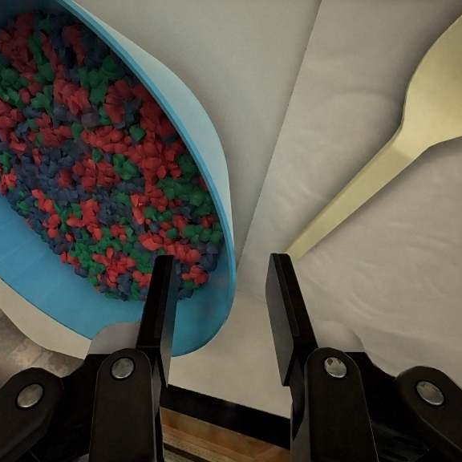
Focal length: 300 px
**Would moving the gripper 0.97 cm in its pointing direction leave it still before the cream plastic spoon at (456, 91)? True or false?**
True.

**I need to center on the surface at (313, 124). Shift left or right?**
Right.

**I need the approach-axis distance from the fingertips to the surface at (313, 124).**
4.4 cm.

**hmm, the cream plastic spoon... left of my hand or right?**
Right.

